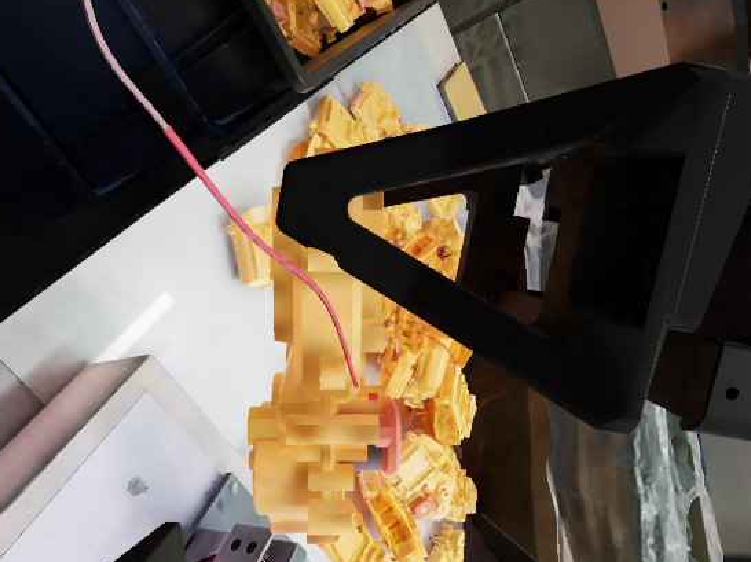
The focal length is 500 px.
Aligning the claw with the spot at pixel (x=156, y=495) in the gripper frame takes 95 mm left and 108 mm down.
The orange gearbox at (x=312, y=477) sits 15 mm from the gripper's fingertips.
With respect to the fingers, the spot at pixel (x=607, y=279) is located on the right.
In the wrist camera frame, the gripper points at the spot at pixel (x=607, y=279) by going up.
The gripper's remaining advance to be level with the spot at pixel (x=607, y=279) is 12 mm.
